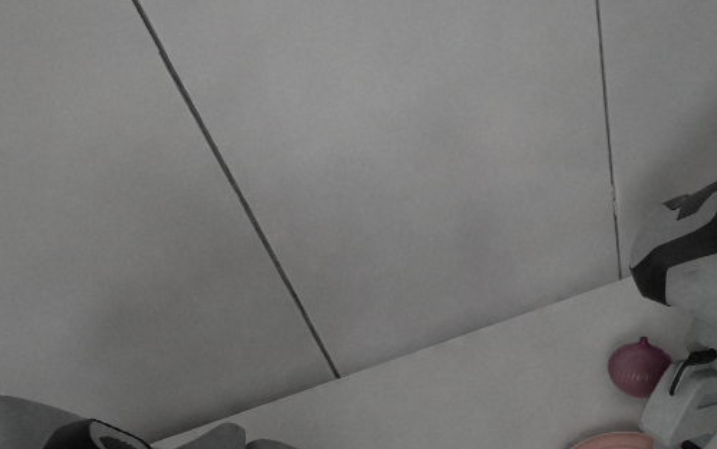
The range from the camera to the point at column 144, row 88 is 74 cm.
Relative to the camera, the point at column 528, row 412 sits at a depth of 95 cm.
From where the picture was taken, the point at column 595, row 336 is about 100 cm away.
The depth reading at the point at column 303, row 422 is 103 cm.
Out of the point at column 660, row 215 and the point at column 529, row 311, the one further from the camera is the point at column 529, row 311.
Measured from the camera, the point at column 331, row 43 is 74 cm away.
